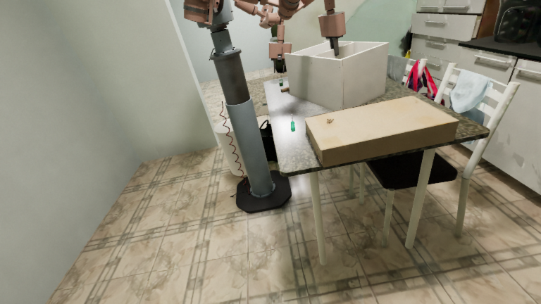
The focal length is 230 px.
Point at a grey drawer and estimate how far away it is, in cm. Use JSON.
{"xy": [458, 24], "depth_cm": 163.4}
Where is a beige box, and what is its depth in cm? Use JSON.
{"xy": [402, 116], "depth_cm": 84.1}
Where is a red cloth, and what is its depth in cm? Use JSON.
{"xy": [432, 88], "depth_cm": 132.6}
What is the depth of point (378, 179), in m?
1.17
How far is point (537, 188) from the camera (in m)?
1.28
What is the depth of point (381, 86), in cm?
118.1
